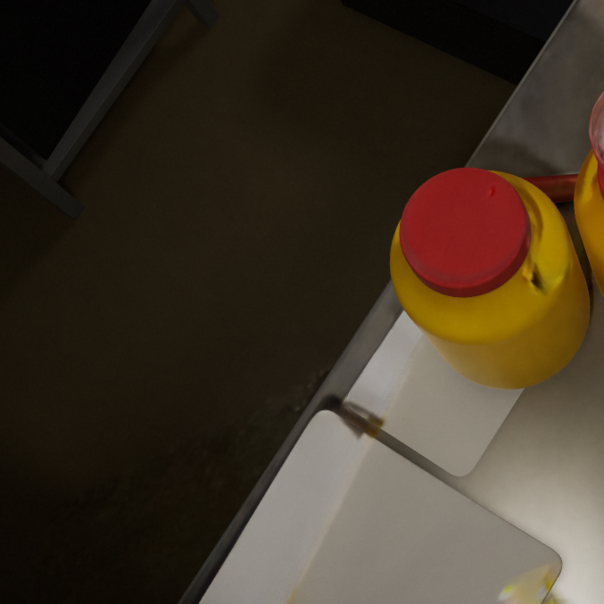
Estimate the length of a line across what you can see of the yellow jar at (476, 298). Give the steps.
Actual size ≈ 14.5 cm
Opposite edges: (420, 330), (572, 244)
Apparent size = √((572 - 420)² + (330 - 244)²) = 175 px
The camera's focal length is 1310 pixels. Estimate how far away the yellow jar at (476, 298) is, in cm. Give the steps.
Distance = focal length · actual size / apparent size = 1310 · 14.5 / 175 = 108.5 cm
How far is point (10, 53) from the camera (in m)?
2.024
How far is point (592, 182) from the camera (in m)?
1.067
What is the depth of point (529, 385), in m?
1.203
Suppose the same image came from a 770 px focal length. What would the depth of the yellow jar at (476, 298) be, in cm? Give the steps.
Distance = focal length · actual size / apparent size = 770 · 14.5 / 175 = 63.8 cm
